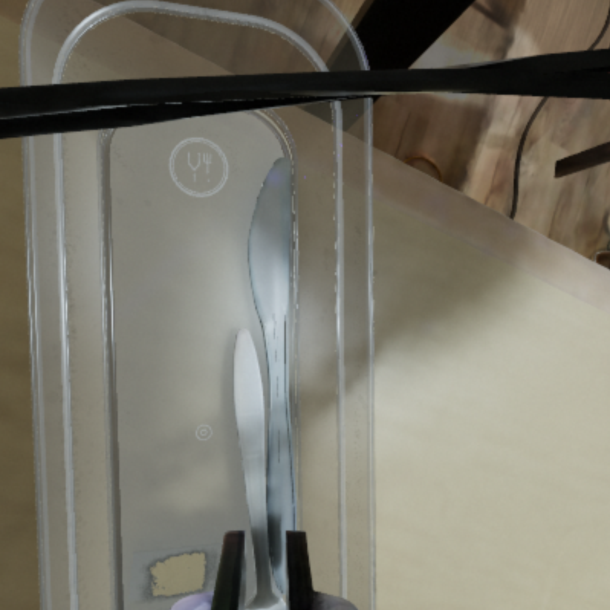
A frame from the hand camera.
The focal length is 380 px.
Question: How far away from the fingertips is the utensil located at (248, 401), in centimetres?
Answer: Estimated at 5.4 cm.

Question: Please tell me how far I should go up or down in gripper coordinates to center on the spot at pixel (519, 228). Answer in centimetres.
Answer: The up/down offset of the spot at pixel (519, 228) from the tool axis, in the gripper frame, is 12.3 cm up.

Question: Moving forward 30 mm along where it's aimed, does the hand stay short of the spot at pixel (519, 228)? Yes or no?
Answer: yes

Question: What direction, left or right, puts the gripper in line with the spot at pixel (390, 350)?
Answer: Hmm, right.

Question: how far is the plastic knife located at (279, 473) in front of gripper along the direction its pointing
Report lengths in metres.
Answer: About 0.012 m along the axis.

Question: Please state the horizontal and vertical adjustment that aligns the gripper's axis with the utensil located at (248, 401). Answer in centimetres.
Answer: Go 0.6 cm left and 5.3 cm up.

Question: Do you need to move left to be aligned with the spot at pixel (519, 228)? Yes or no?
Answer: no

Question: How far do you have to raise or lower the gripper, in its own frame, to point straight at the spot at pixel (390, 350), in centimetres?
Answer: The TCP, moving up or down in the end effector's frame to center on the spot at pixel (390, 350), needs to go 6.8 cm up.

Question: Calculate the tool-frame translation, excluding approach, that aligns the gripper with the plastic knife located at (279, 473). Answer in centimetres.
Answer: The gripper should go 0.5 cm right and 2.5 cm up.

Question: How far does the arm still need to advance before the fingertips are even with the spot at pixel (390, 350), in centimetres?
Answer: 3.2 cm forward.

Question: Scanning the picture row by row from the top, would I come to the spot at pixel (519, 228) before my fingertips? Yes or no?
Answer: Yes.

